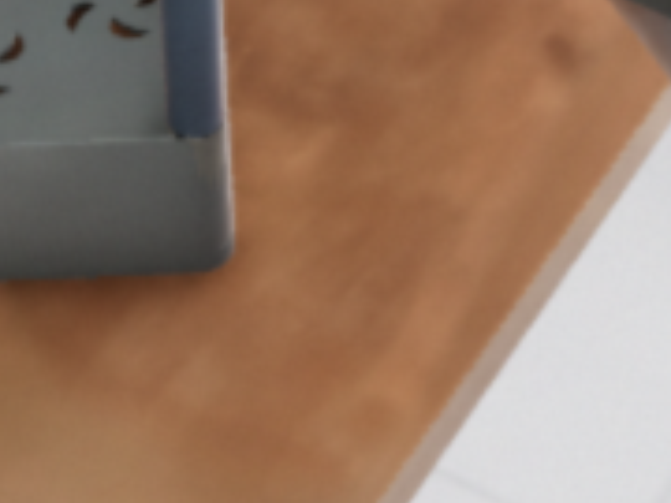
Estimate depth: pixel [20, 109]. Use millimetres. Format: JSON Answer: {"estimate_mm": 617}
Depth estimate for pixel [42, 1], please. Use millimetres. Format: JSON Answer: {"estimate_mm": 643}
Estimate how far from the lens the leg near [199, 42] is. Use millimetres. Format: JSON Answer: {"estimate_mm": 579}
Quick one: depth of the dark perforated tray near [72, 191] in millimetres? Format: JSON Answer: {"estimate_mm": 621}
If I'm looking through this camera, how far away is pixel [91, 124] in millimetres? Format: JSON Answer: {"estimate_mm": 614}
